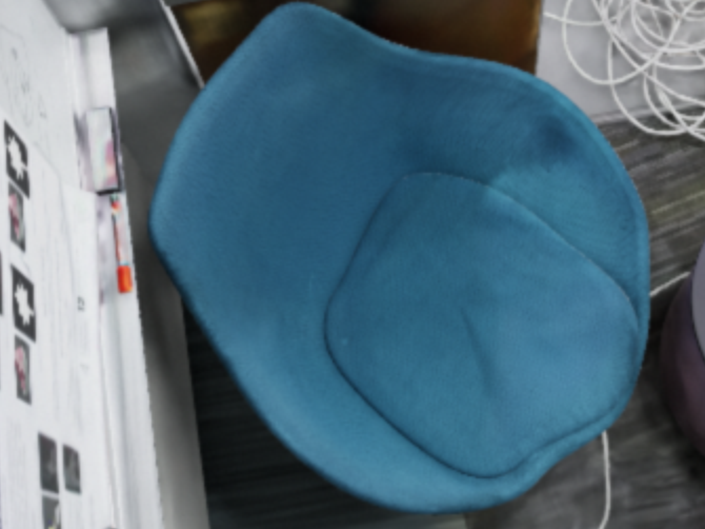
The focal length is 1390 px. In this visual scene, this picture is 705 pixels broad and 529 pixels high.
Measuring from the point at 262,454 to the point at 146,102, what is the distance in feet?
2.499

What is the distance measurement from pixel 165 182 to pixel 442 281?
573mm

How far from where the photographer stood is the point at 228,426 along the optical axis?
2.740 metres

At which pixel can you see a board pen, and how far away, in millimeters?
[116, 201], 1991 millimeters

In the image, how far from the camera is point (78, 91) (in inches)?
80.99

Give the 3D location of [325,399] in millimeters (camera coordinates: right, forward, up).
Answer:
(-45, 2289, -222)

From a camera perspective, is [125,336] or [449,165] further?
[449,165]

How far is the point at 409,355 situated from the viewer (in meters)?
2.350

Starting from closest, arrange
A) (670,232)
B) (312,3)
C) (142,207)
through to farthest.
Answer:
(312,3)
(142,207)
(670,232)

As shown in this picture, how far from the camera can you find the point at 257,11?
2179 millimetres

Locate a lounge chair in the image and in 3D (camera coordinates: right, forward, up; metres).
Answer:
(474, 194), at (0.213, 2.419, 0.121)

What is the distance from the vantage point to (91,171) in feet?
6.620

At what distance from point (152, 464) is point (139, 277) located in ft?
1.982

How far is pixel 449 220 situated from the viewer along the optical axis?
241.4 centimetres

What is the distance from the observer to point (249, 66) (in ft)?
6.956

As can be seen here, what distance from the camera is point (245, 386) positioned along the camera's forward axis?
2179 millimetres

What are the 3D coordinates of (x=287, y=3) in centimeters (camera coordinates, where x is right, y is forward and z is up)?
(-10.2, 216.8, 40.8)

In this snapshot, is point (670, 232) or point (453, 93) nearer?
point (453, 93)

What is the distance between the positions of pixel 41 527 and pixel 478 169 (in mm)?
1181
